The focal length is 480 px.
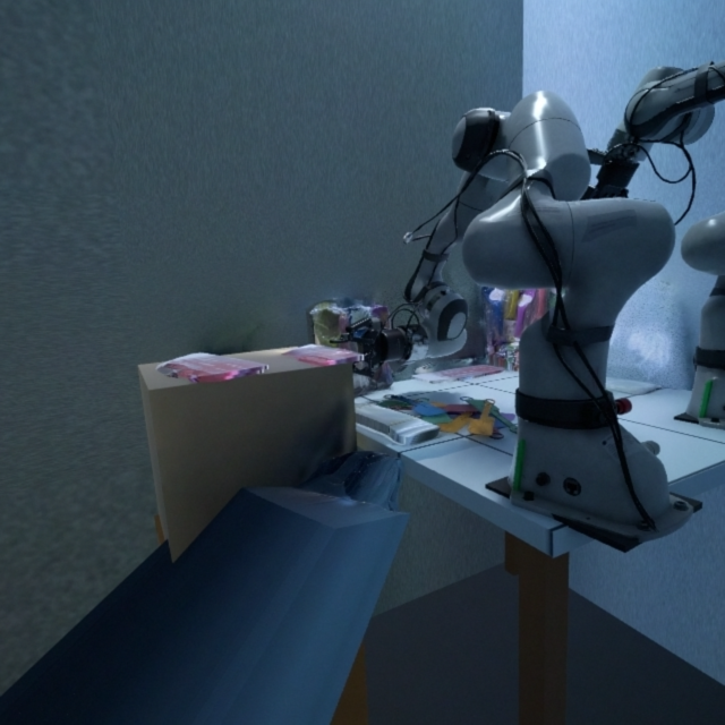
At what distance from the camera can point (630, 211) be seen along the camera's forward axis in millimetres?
567

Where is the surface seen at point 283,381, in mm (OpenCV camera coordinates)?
(-141, 33, 856)

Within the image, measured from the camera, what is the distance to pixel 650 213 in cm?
56.6

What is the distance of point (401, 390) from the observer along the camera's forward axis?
4.372 ft

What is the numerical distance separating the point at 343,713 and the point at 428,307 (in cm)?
90.9

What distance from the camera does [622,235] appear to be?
56.3 centimetres

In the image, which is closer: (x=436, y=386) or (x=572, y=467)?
(x=572, y=467)

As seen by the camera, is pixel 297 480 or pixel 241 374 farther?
pixel 297 480

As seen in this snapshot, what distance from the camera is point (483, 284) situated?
0.64 metres

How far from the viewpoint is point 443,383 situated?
1.39 meters

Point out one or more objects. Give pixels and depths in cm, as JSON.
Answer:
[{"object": "brown cardboard box", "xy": [297, 401], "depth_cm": 87.3}, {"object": "orange spatula", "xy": [487, 426], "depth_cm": 93.6}, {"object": "bagged spatulas", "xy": [337, 356], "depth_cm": 94.3}]

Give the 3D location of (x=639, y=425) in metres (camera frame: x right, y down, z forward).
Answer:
(0.536, 0.122, 0.929)

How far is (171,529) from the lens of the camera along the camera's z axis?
0.79 metres

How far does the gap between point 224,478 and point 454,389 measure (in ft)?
2.30

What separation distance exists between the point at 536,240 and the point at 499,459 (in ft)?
1.24

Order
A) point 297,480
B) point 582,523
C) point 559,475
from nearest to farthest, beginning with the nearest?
1. point 582,523
2. point 559,475
3. point 297,480

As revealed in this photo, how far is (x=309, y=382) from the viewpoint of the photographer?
880 mm

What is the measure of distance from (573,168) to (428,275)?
1.760 ft
